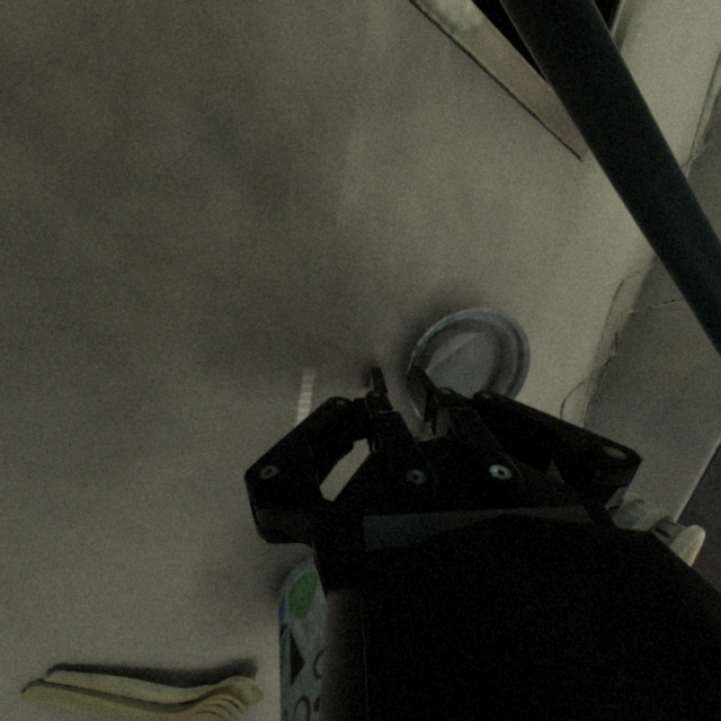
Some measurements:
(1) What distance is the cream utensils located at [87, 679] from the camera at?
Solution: That's 13.9 cm.
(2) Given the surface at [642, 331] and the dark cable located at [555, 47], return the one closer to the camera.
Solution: It looks like the dark cable located at [555, 47] is nearer.
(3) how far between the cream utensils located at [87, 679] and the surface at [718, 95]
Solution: The distance is about 70.8 cm.
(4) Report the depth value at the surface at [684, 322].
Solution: About 27.1 cm.
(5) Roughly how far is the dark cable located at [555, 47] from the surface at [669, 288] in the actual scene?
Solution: 40.4 cm
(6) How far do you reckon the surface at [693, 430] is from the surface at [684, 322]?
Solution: Approximately 11.8 cm.
